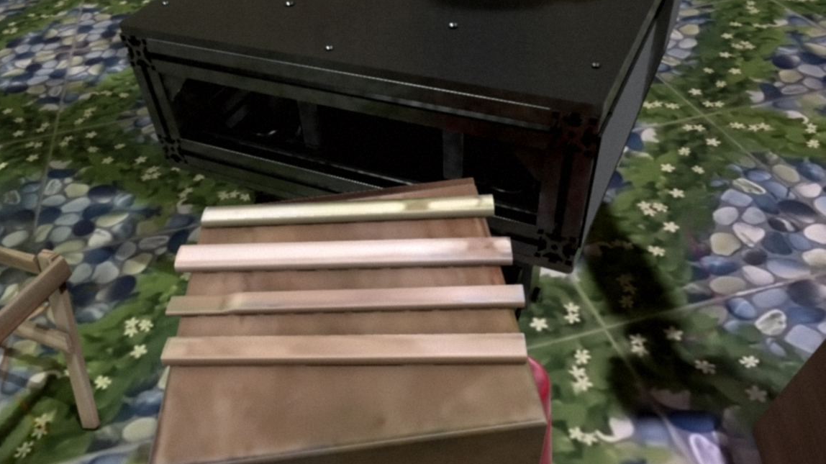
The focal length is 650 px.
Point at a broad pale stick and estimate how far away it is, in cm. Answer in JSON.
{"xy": [436, 248], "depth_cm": 46.6}
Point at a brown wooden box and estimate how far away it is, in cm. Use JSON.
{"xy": [445, 447], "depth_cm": 37.7}
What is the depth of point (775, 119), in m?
1.168
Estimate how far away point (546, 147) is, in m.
0.550
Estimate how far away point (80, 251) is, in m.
1.085
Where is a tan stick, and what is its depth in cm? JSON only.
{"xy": [356, 344], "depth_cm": 41.1}
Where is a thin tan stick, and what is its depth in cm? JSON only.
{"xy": [319, 216], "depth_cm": 50.6}
